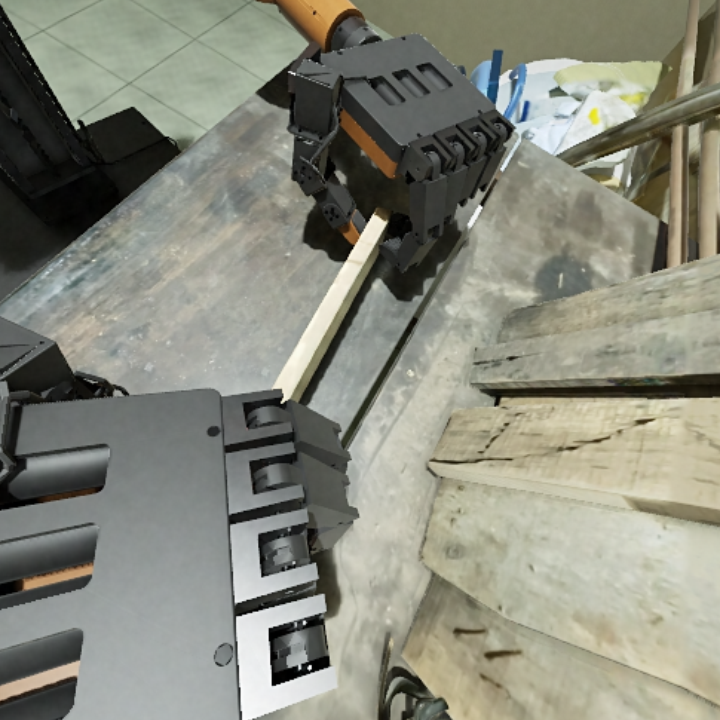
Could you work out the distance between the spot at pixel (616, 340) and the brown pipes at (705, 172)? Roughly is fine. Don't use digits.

Sixty-three centimetres.

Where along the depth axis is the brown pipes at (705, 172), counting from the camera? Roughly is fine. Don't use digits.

Sixty-two centimetres.

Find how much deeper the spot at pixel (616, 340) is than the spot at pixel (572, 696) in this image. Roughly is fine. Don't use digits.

Seven centimetres.

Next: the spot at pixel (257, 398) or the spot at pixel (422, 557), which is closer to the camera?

The spot at pixel (257, 398).

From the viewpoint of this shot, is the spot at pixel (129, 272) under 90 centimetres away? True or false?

True.

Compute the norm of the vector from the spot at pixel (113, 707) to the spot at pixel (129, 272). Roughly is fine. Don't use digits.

Thirty-eight centimetres.

